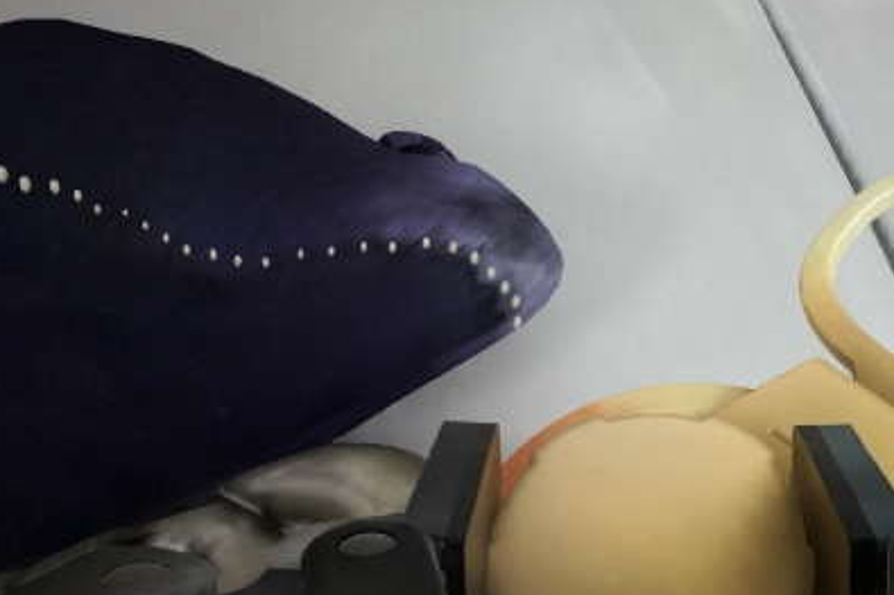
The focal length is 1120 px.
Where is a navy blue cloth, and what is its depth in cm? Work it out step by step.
Pixel: (66, 256)
Edges: (9, 20), (182, 513)
Span in pixels = sqrt((182 - 9)**2 + (513 - 20)**2) = 522 px
Actual span ~ 19.1 cm
Depth = focal length * actual span / span in pixels = 1120 * 19.1 / 522 = 41.0 cm
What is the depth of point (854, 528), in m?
0.112
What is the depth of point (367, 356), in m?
0.421
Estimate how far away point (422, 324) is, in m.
0.429
